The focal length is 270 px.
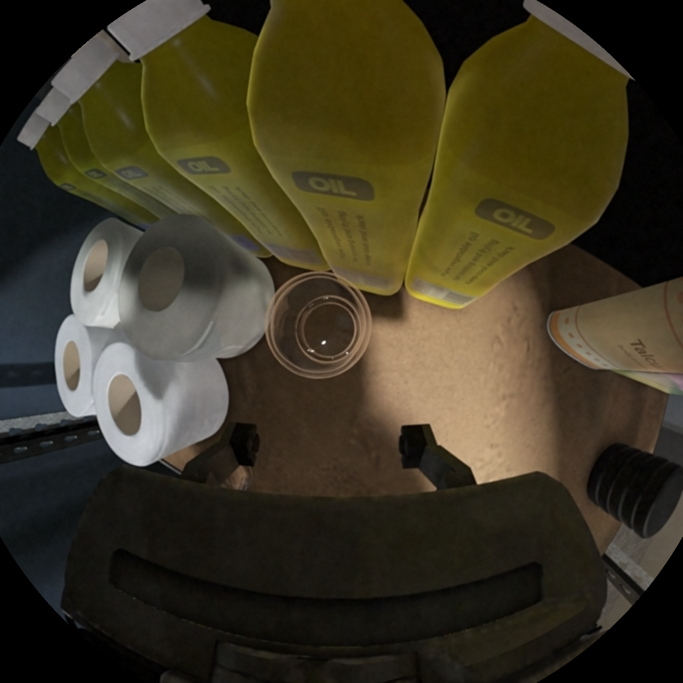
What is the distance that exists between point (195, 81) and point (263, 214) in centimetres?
8.7

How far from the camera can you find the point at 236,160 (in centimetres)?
8.2

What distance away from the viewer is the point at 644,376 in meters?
0.149

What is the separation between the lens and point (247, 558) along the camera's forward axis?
0.060m

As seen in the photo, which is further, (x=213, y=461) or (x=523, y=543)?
(x=213, y=461)

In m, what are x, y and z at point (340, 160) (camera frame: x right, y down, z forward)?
(0.000, -0.049, 0.062)

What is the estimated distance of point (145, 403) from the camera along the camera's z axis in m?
0.158

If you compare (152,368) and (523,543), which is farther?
(152,368)

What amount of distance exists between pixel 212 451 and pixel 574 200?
164 mm

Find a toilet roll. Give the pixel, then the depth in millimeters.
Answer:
(130, 390), 194 millimeters

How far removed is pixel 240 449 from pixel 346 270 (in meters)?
0.128

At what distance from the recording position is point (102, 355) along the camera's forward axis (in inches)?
6.61

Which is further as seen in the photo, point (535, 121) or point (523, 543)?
point (523, 543)

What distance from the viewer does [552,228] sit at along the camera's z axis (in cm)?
6.2

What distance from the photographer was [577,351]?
0.182m

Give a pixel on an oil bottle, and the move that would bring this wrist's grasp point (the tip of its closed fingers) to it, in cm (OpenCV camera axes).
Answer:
(344,117), offset (0.8, -9.9, -8.9)

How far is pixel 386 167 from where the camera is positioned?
61 mm

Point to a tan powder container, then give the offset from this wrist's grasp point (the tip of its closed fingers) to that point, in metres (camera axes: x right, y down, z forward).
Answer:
(581, 332), offset (0.199, -0.055, 0.021)

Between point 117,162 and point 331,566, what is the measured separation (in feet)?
0.637

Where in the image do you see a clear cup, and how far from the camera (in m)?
[325, 339], 0.152 m

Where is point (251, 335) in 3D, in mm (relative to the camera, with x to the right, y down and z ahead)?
(-76, -5, 221)
